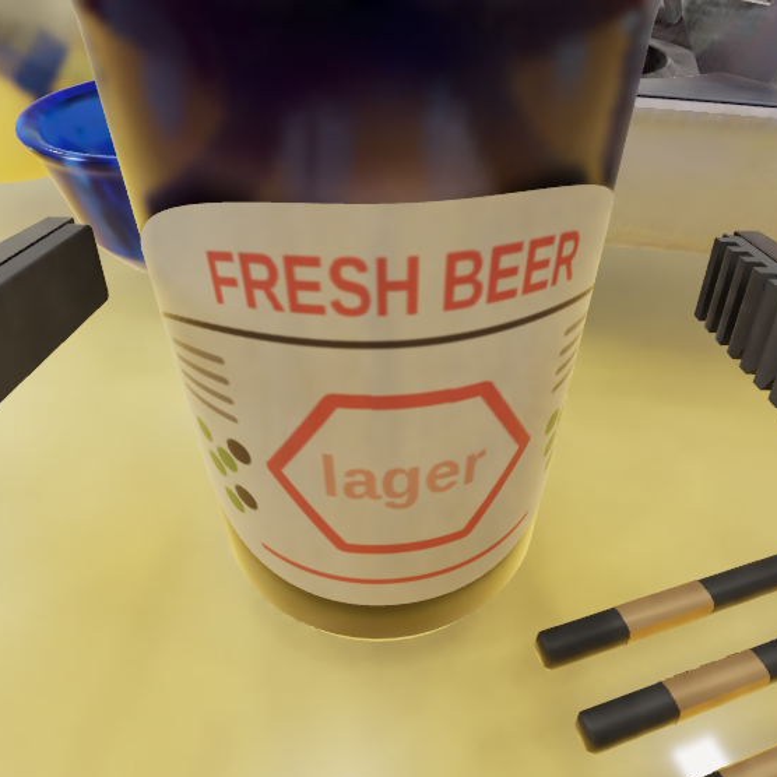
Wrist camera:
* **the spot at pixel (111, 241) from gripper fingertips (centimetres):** 17
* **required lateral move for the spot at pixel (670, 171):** right
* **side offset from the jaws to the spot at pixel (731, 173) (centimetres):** right by 10
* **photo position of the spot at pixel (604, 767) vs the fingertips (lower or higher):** lower
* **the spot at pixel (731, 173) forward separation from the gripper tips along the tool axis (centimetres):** 11
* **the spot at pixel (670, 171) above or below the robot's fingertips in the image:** above
